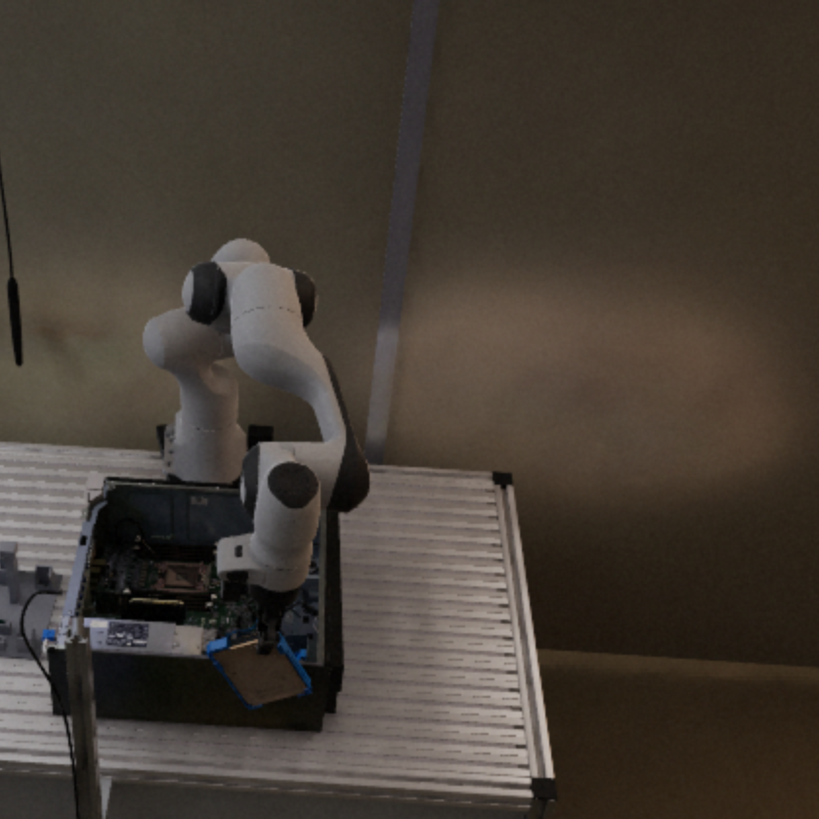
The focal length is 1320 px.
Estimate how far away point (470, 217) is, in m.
2.605
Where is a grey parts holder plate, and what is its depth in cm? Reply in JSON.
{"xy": [12, 583], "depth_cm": 237.3}
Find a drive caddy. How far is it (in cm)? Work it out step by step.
Location: (241, 661)
Endpoints: (225, 677), (296, 657)
Apparent size = sqrt((296 - 225)^2 + (677 - 657)^2) = 74 px
True size ≈ 11.6 cm
Depth = focal length * true size / apparent size = 1320 * 11.6 / 74 = 206.9 cm
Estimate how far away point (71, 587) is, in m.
2.218
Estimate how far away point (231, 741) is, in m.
2.189
